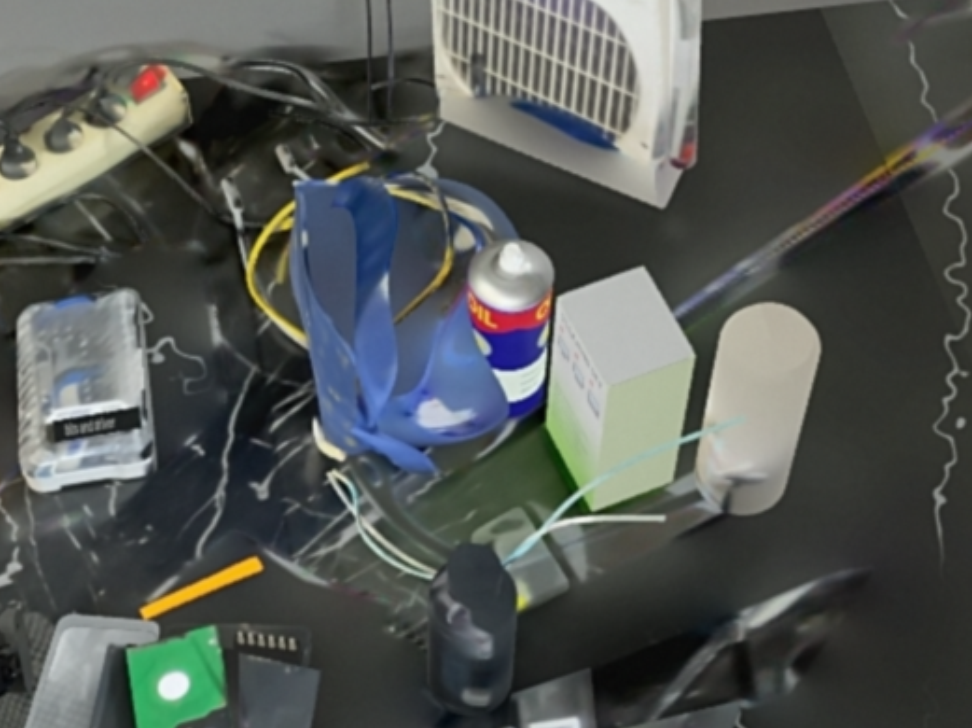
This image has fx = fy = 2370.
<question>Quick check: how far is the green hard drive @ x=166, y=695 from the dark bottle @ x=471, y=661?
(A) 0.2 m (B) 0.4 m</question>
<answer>A</answer>
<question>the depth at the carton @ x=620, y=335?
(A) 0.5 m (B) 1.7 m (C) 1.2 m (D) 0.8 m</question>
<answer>B</answer>
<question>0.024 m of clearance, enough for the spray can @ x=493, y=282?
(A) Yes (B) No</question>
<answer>B</answer>
